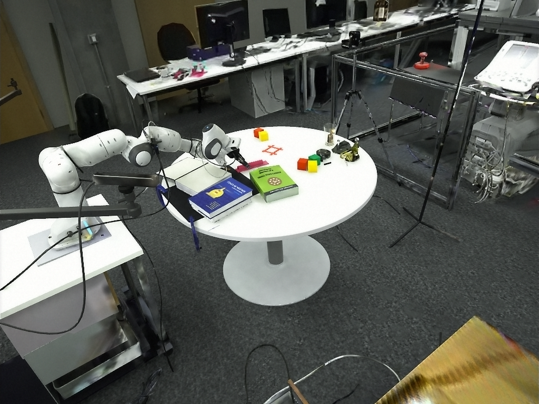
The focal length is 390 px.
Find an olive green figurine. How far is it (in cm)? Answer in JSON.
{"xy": [350, 155], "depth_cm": 223.4}
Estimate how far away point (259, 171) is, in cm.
211.1
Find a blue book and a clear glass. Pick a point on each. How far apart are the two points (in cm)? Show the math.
Blue book: at (210, 205), depth ≈ 183.4 cm
Clear glass: at (329, 127), depth ≈ 242.0 cm
Gap in the image plane ≈ 80.0 cm
Depth gap = 242.0 - 183.4 = 58.6 cm
Distance = sqrt(gap in the image plane^2 + depth gap^2) = sqrt(80.0^2 + 58.6^2) = 99.2 cm
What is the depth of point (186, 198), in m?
2.037
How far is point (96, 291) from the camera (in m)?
1.698
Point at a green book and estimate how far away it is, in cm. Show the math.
Location: (283, 187)
Opposite edges: (255, 187), (290, 178)
Apparent size = sqrt((290 - 255)^2 + (187 - 178)^2) = 36 px
Real size ≈ 18.6 cm
Depth = focal length * real size / apparent size = 390 * 18.6 / 36 = 201.5 cm
